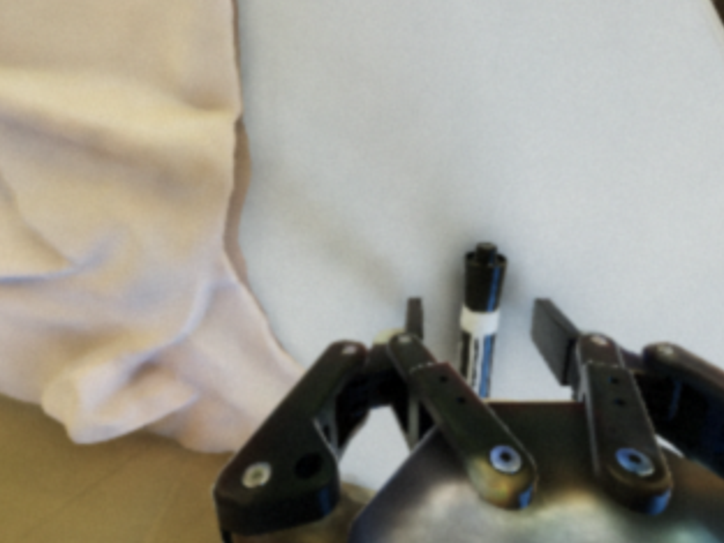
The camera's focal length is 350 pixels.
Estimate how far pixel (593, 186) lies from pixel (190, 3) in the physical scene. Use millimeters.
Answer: 168 mm
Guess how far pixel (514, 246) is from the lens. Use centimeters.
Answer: 15.1 cm
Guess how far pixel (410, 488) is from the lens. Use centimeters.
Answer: 7.0 cm
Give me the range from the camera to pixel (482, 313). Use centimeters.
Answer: 14.8 cm
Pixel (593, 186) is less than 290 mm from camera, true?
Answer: yes
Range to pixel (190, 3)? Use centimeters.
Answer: 13.0 cm
